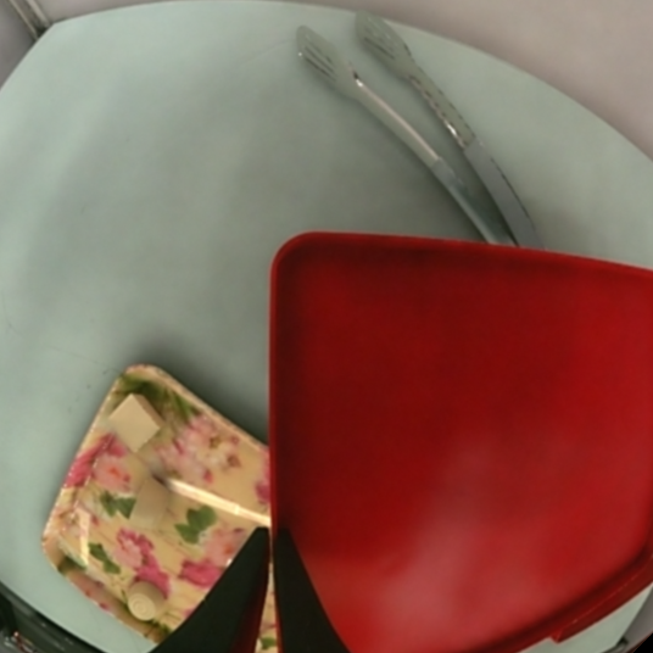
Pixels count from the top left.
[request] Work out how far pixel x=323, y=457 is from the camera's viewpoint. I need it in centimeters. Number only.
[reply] 10.2
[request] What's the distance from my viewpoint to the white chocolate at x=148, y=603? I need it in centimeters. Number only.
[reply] 15.5
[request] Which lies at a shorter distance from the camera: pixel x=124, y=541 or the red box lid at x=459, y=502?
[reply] red box lid at x=459, y=502
